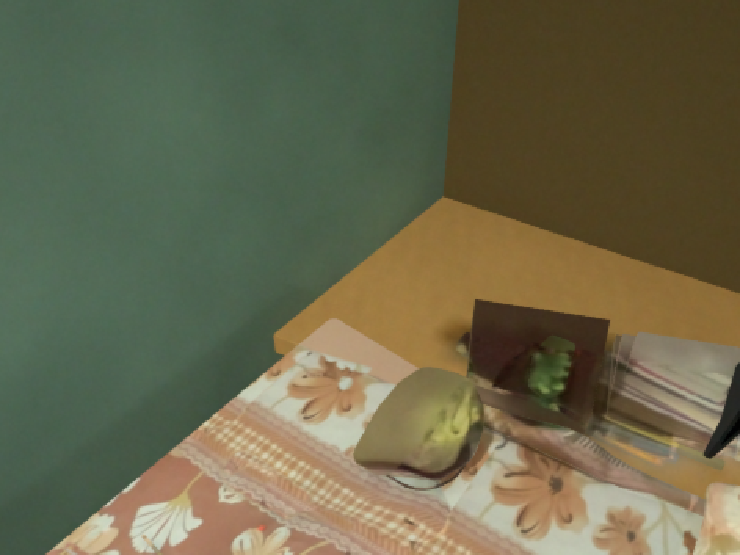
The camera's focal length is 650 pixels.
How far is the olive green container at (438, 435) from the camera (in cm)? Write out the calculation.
Actual size ≈ 11.7 cm
Opposite edges: (379, 405), (474, 453)
Apparent size = √((474 - 379)² + (453 - 405)²) = 106 px
Depth = focal length × actual size / apparent size = 650 × 11.7 / 106 = 71.7 cm
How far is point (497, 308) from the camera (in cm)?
122.7
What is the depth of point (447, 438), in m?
0.682
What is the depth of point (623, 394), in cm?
111.4
